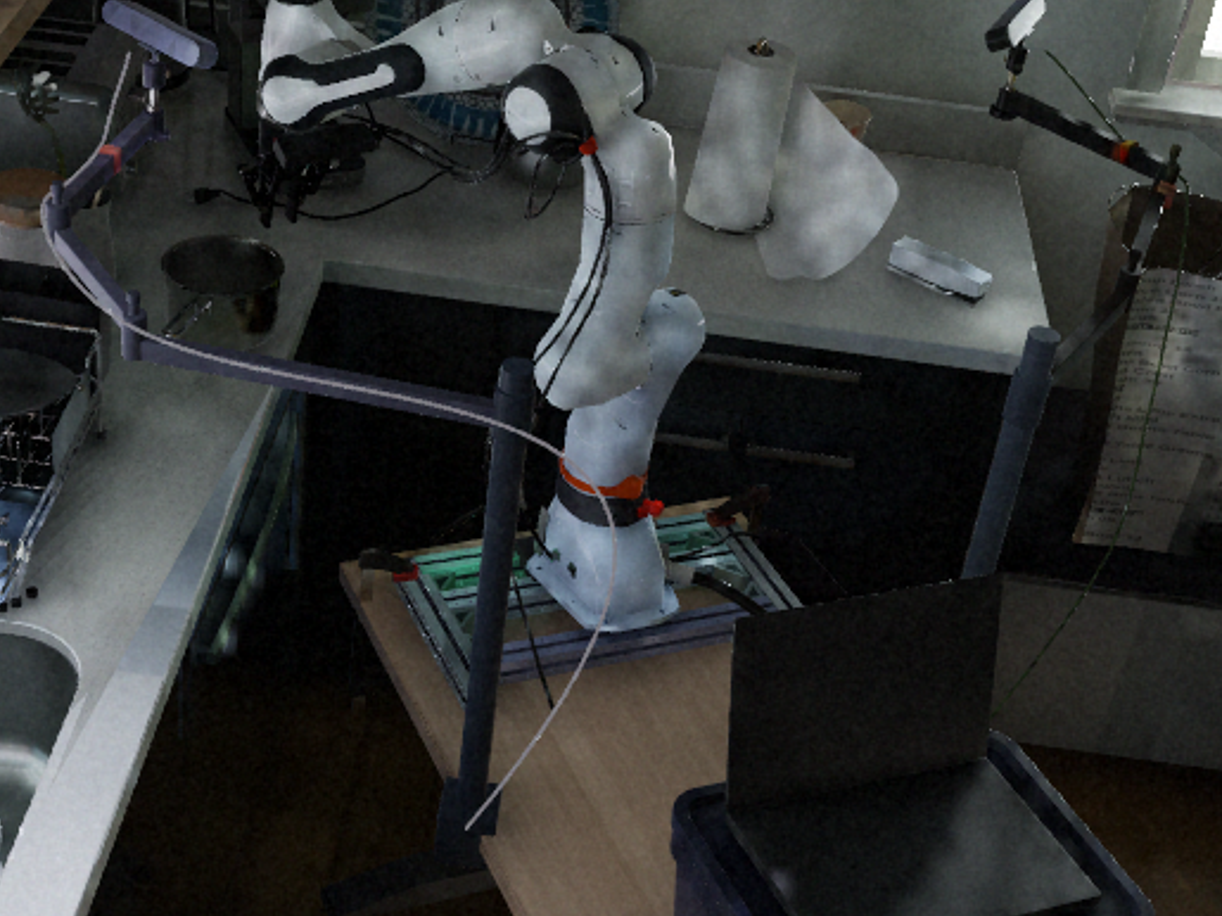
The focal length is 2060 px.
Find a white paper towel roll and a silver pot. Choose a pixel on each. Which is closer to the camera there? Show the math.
White paper towel roll: at (815, 210), depth ≈ 332.4 cm
Silver pot: at (212, 278), depth ≈ 299.2 cm
Depths: 299.2 < 332.4
Answer: silver pot
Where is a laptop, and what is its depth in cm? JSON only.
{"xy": [940, 831], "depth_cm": 213.3}
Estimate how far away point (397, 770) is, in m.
3.571
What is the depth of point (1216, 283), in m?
3.147
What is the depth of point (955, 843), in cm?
212.0
